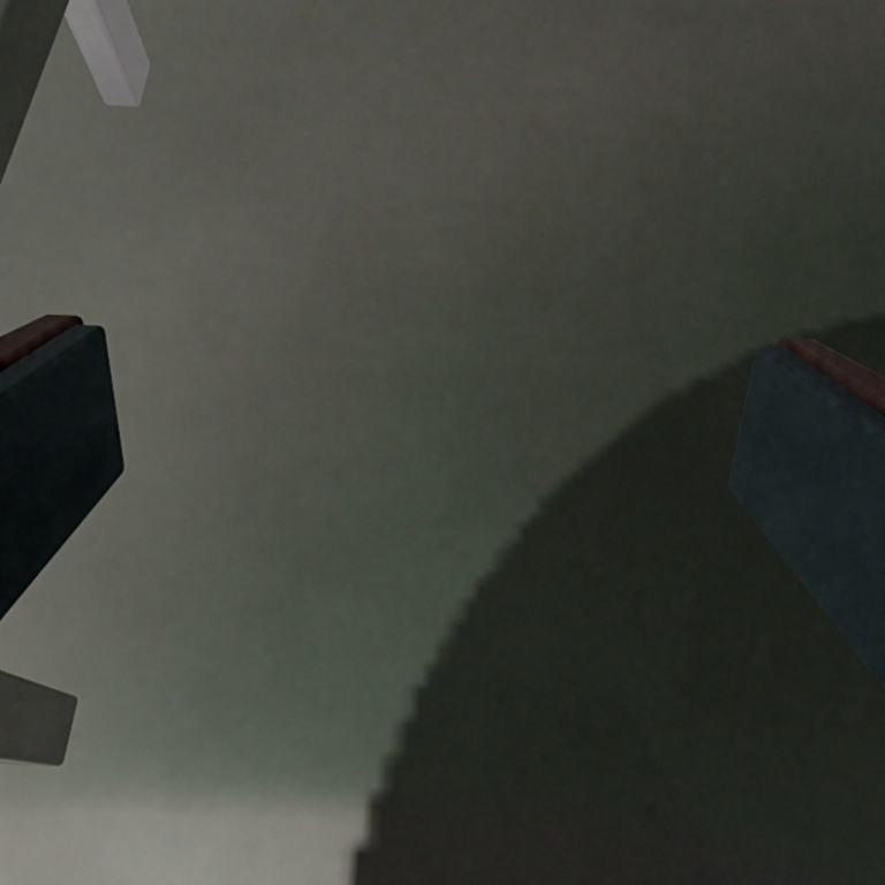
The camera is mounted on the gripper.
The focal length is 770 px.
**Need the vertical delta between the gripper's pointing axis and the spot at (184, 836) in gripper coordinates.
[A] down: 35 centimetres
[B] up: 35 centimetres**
A

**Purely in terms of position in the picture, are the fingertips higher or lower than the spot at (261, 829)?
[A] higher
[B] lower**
A

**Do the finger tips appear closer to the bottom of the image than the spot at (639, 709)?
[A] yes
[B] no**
B

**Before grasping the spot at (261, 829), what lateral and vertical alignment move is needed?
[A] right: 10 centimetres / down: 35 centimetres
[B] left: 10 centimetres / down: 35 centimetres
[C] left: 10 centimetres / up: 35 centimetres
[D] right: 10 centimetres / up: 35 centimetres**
B

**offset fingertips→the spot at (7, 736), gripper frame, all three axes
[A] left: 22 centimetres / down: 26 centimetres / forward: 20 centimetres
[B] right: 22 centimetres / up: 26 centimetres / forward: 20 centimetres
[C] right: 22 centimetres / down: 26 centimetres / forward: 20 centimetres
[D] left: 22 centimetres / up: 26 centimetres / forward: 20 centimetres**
A

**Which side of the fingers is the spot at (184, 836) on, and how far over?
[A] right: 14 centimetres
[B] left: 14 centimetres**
B

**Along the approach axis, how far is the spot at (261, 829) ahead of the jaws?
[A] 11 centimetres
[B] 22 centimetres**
B

